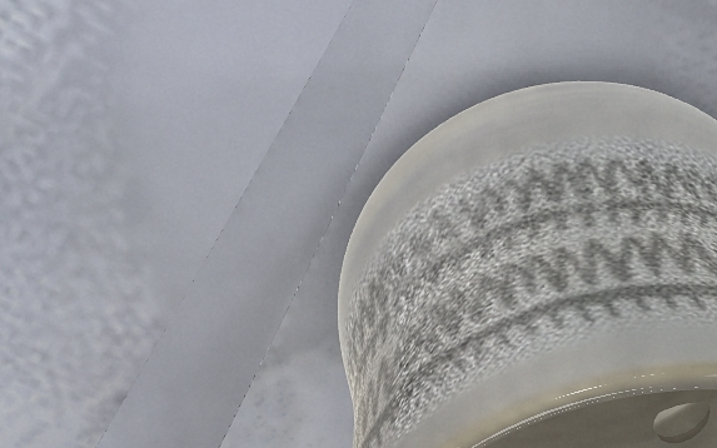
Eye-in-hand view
Operator: How far is the spot at pixel (247, 185) from me, looking through this camera? (Unit: inches) Roughly is fine. Answer in a sentence.
Robot: The camera's distance to the spot at pixel (247, 185) comes out to 10 inches.
Operator: What depth would a depth sensor at the camera report for the spot at pixel (284, 63)? (Unit: inches) Roughly is fine. Answer in a sentence.
Robot: The distance from the camera to the spot at pixel (284, 63) is 9 inches.
Operator: The spot at pixel (655, 259) — depth? (Unit: inches) Roughly is fine. Answer in a sentence.
Robot: In this image, the depth of the spot at pixel (655, 259) is roughly 7 inches.
Operator: If I drew a straight line from the spot at pixel (247, 185) to the spot at pixel (598, 300), how long would it be? (Unit: inches) Roughly is fine. Answer in a sentence.
Robot: As the crow flies, the spot at pixel (247, 185) to the spot at pixel (598, 300) is 4 inches.
Operator: what is distance between the spot at pixel (494, 359) and the spot at pixel (454, 71)
(Unit: inches) Roughly is fine. Answer in a sentence.
Robot: A string stretched from the spot at pixel (494, 359) to the spot at pixel (454, 71) would measure 3 inches.
Operator: What distance is there between the spot at pixel (655, 259) and the spot at pixel (8, 148)? (Unit: inches) Roughly is fine. Answer in a sentence.
Robot: The estimated distance from the spot at pixel (8, 148) to the spot at pixel (655, 259) is 5 inches.
Operator: The spot at pixel (494, 359) or the spot at pixel (454, 71): which one is nearer the camera? Answer in a sentence.
Robot: The nearer to the camera, of the spot at pixel (494, 359) and the spot at pixel (454, 71), is the spot at pixel (494, 359).
Operator: What's the depth to the spot at pixel (8, 148)? (Unit: inches) Roughly is fine. Answer in a sentence.
Robot: From the lens, the spot at pixel (8, 148) is about 9 inches away.
